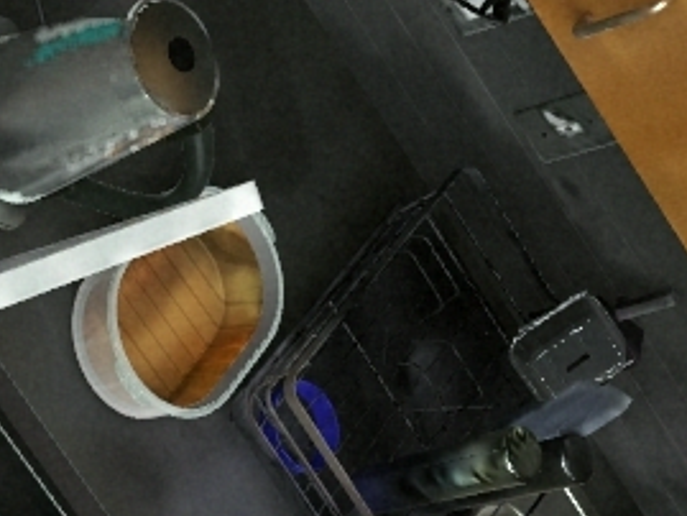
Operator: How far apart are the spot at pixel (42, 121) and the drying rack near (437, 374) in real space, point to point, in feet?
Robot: 2.2
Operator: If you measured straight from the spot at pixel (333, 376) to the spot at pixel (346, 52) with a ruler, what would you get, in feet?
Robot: 1.2
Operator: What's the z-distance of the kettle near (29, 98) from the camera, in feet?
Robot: 10.9
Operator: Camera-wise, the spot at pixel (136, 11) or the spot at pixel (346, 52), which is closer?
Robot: spot at pixel (136, 11)
